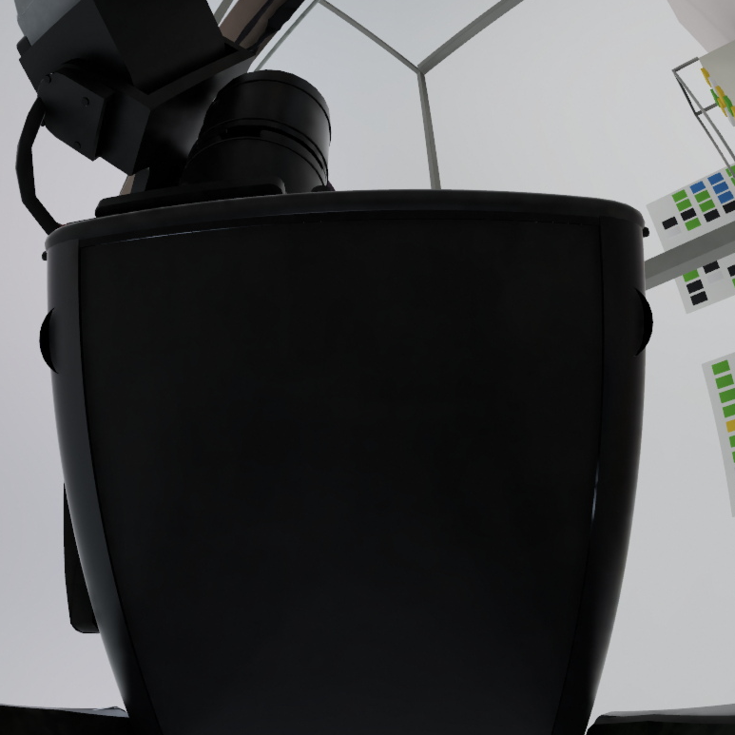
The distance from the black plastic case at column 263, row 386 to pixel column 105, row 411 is 2.1cm.
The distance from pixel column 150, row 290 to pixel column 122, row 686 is 6.1cm.
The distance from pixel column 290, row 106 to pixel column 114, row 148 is 7.2cm.
